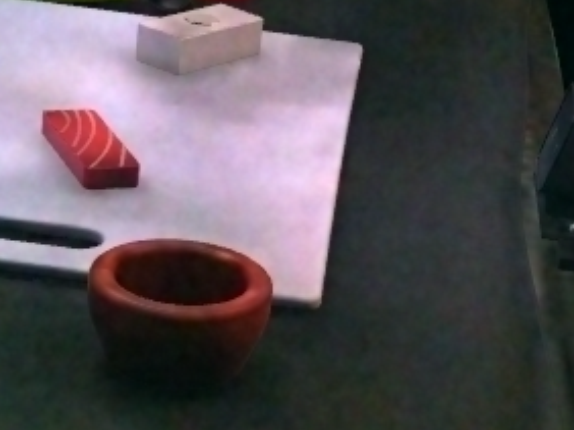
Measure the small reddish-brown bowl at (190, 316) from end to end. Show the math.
Physical size ≈ 6.6 cm
Edges: (90, 313), (270, 313)
Size in pixels = 270 - 90 = 180 px
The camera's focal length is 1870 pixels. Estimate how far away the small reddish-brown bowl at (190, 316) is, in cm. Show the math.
Distance = focal length * physical size / size in pixels = 1870 * 6.6 / 180 = 68.6 cm
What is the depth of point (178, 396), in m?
0.692
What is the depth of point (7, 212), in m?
0.808
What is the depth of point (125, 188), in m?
0.849
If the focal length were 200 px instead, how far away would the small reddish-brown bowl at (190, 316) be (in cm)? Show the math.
Distance = focal length * physical size / size in pixels = 200 * 6.6 / 180 = 7.3 cm
